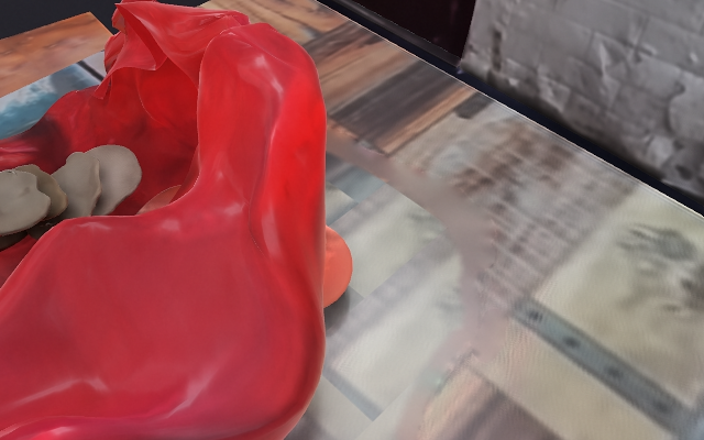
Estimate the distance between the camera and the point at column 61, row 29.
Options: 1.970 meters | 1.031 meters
1.031 meters
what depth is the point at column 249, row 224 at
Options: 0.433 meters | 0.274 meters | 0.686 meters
0.274 meters
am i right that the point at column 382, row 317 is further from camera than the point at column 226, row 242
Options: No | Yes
Yes
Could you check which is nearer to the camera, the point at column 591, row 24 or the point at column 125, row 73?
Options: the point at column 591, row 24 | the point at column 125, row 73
the point at column 125, row 73
